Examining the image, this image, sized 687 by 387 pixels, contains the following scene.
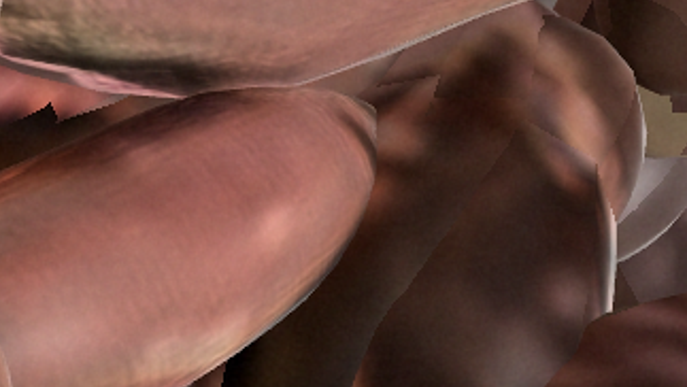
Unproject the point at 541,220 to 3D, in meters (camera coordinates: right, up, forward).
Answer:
(0.031, -0.004, 0.179)

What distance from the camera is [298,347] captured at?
17.2 centimetres

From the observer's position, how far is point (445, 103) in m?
0.187

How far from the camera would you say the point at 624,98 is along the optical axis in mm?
198

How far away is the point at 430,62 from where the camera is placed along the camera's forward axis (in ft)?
0.643

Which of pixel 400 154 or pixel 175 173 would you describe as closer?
pixel 175 173

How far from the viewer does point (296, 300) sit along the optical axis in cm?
16.8

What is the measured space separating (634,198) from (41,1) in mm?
173

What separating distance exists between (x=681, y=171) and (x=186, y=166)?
0.576ft

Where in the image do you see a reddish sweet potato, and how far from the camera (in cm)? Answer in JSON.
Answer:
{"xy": [183, 271], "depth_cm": 14.6}

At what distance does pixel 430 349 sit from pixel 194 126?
47mm

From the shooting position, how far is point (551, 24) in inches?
7.99

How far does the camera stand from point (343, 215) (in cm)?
17.1

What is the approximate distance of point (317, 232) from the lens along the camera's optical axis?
16.5 cm

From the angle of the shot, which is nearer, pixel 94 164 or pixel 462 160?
pixel 94 164

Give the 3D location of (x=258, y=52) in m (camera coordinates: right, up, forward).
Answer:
(-0.012, 0.020, 0.168)

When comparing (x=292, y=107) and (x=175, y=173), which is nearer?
(x=175, y=173)
